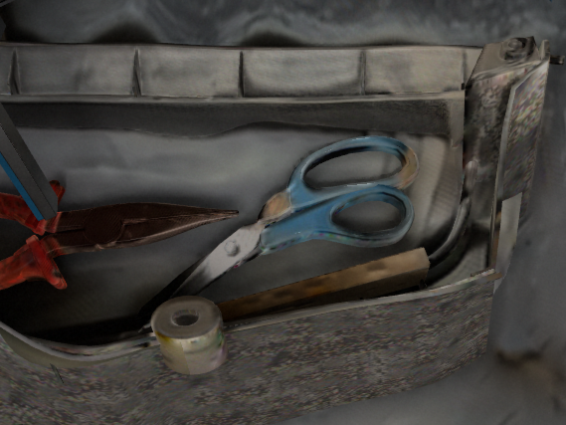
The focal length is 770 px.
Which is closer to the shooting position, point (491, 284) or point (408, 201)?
point (491, 284)

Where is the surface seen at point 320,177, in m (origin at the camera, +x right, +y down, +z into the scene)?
(0.022, -0.020, 0.448)

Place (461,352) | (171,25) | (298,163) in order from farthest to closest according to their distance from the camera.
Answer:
1. (171,25)
2. (298,163)
3. (461,352)

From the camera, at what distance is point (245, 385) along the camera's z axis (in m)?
0.402

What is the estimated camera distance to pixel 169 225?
16.70 inches

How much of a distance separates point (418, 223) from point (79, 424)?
212mm

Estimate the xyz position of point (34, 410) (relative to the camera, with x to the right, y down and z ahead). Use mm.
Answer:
(-126, 100, 389)

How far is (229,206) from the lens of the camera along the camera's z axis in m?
0.450

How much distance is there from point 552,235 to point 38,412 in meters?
0.294

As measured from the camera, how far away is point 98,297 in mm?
429

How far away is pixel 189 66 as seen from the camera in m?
0.466

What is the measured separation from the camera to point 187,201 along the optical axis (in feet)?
1.478

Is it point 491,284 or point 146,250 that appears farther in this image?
point 146,250

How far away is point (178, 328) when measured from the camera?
1.193 feet

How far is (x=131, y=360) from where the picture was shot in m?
0.371

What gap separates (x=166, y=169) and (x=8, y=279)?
0.353ft

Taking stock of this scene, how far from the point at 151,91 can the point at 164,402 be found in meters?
0.187
